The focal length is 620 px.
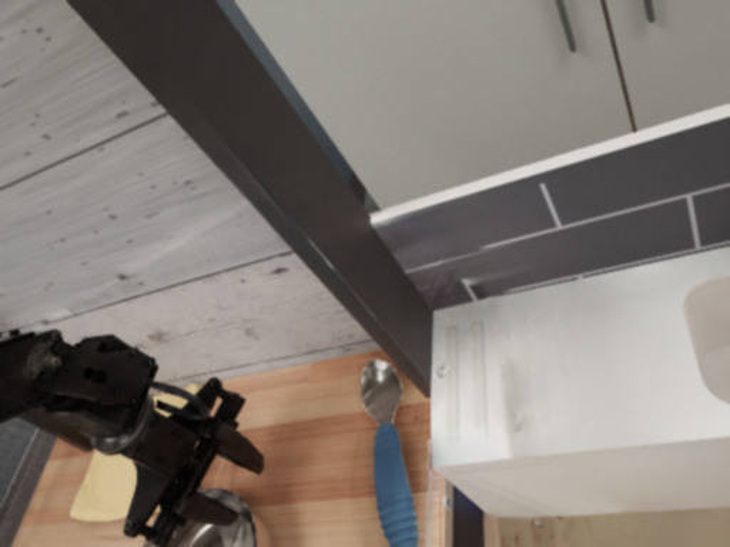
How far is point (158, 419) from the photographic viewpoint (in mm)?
348

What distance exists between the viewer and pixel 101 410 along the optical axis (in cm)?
31.6

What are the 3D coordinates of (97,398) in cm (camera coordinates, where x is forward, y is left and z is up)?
(30.9, 13.4, -6.3)

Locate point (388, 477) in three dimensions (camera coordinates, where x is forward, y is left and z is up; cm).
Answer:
(36.8, -1.4, -12.2)

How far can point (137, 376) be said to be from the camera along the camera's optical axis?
1.090 feet

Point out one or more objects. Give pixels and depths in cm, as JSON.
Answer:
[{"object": "spoon", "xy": [377, 403], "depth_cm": 42.4}]

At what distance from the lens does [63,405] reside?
0.313m

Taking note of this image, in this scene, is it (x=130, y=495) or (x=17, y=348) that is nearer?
(x=17, y=348)

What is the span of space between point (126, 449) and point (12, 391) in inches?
2.95

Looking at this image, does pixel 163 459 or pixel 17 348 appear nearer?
pixel 17 348

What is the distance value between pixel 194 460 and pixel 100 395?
85 mm

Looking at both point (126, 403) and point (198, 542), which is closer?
point (126, 403)

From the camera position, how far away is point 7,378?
0.275m

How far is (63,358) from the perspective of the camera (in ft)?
0.967

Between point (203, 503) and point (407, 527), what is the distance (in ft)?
0.410

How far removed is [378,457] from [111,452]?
15.4cm

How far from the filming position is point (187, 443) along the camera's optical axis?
1.198 feet

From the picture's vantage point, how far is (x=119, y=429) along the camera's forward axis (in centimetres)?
32.4
